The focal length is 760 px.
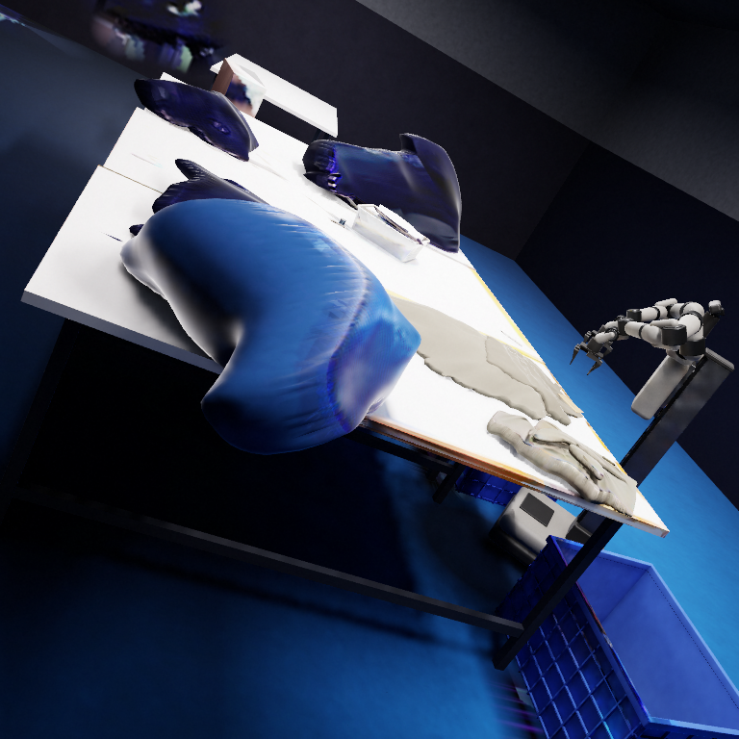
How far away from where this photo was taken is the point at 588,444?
9.026 ft

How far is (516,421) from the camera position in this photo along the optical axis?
2.41 m

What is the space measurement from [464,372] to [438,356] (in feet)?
0.35

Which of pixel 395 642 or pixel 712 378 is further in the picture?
pixel 712 378

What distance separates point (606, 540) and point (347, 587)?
86.5 centimetres

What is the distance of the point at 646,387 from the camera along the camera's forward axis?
3170 millimetres

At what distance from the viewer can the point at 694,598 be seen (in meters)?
4.06

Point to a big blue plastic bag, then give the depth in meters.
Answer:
(386, 342), 1.871 meters

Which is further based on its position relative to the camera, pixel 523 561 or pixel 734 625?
pixel 734 625

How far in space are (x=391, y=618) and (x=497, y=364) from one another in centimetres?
97.9

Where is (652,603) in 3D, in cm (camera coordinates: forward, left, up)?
(303.4, -113.6, -94.0)

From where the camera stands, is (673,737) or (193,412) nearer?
(673,737)

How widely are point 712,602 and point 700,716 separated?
162.3 cm

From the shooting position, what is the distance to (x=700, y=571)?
14.516 ft

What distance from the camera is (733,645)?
3826 mm

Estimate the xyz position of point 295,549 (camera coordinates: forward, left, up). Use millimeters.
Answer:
(2733, 266, -652)

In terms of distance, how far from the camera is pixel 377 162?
4233mm

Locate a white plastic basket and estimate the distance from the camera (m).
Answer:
(380, 236), 3.679 m

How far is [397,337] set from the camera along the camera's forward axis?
193.7 cm
